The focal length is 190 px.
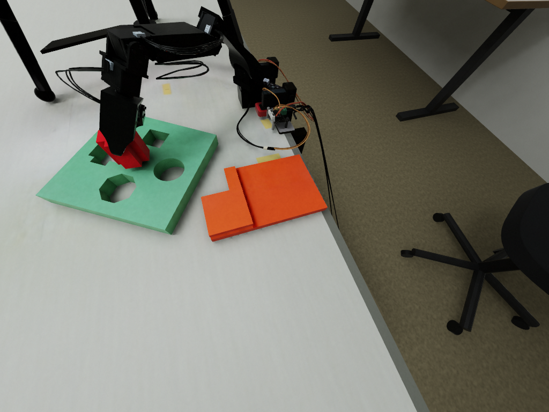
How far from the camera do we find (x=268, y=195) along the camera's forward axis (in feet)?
0.917

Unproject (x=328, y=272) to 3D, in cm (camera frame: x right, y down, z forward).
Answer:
(7.2, 8.9, 25.0)

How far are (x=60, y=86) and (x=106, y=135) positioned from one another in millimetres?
309

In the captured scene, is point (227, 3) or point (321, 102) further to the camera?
point (321, 102)

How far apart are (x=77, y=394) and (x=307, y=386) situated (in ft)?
0.736

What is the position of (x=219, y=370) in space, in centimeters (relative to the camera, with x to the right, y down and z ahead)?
(-5.8, 17.3, 19.5)

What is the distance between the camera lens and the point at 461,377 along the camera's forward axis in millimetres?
817

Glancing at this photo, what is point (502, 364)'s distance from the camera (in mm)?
854

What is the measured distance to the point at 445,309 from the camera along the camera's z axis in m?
0.935

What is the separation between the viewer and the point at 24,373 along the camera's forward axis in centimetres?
18.1

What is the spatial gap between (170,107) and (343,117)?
148.8 centimetres

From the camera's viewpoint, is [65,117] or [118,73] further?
[65,117]

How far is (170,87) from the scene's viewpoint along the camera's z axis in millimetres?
384

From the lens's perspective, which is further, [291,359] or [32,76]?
[32,76]

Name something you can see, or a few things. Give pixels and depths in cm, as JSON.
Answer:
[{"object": "green board", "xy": [71, 181], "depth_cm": 24.9}, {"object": "orange stepped block", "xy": [255, 195], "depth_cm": 27.7}]

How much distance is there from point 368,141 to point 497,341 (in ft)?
4.303

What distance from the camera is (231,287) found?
231mm

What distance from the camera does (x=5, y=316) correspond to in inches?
7.80
